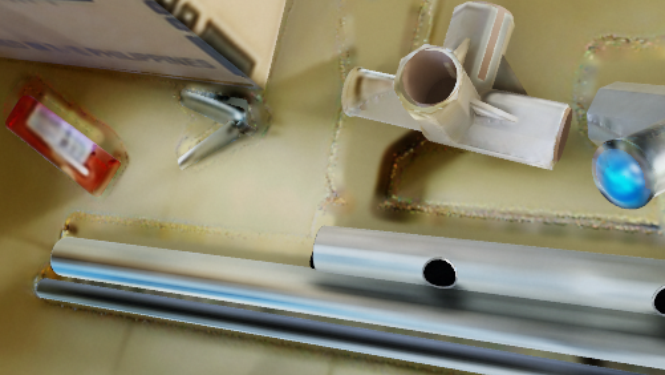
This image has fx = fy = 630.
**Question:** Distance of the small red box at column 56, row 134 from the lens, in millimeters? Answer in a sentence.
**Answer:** It's 352 millimeters away.

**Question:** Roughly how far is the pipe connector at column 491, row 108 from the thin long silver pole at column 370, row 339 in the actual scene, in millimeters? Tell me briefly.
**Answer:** ~107 millimeters

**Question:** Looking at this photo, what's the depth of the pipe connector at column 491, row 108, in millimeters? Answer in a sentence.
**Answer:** I'd say 240 millimeters.

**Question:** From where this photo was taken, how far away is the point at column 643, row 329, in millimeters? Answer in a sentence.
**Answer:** The camera is 219 millimeters from the point at column 643, row 329.

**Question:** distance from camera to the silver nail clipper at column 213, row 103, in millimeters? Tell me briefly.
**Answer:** Roughly 324 millimeters from the viewpoint.

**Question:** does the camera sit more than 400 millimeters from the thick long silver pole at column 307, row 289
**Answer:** No.

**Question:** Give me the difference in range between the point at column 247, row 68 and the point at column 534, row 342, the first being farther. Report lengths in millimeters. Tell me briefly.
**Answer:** By about 65 millimeters.

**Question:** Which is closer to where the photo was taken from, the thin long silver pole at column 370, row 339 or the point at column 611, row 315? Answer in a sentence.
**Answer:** I'd say the point at column 611, row 315.

